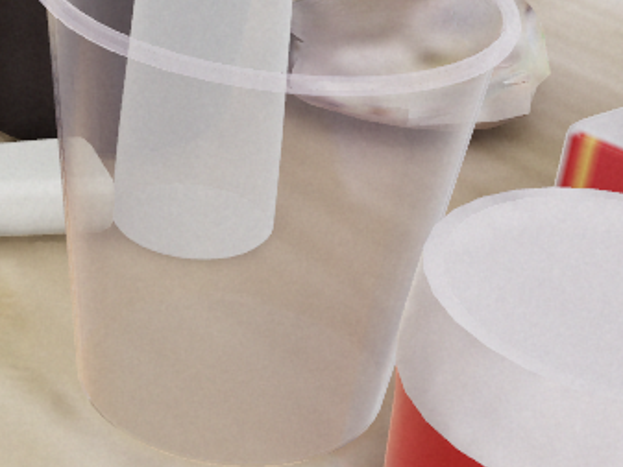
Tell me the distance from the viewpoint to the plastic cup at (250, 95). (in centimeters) 21.9
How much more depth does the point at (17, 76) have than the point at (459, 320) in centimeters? 13.0
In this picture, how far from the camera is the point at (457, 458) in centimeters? 21.9
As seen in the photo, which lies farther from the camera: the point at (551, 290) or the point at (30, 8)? point at (30, 8)
